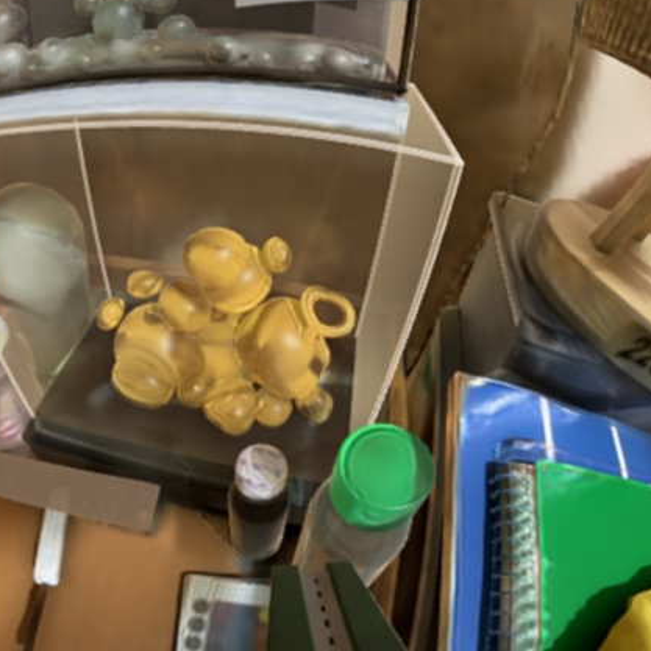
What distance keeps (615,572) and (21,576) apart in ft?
0.933

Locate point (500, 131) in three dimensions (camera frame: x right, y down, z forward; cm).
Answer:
(12.1, -13.1, 26.1)

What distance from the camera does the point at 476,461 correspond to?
0.160 metres

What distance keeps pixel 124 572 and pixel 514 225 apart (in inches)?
11.71

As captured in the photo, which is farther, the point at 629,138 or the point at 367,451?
the point at 629,138

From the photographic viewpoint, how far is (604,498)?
145mm

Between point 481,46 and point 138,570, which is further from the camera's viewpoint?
point 481,46

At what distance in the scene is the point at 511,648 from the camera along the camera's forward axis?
0.101 m

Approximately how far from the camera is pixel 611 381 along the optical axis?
0.615ft

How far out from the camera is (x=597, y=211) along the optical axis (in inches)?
8.80

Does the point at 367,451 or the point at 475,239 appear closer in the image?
the point at 367,451

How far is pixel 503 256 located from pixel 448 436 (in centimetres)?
11.1

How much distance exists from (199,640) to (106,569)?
6.5cm

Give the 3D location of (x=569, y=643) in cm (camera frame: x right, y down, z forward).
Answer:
(8.6, 10.0, 10.1)

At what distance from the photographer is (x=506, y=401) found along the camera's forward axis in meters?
0.184

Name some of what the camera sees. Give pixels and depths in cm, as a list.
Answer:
- long ruler (39, 489): 19.3 cm

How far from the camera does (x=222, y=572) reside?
0.648 feet

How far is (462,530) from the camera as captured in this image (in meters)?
0.139
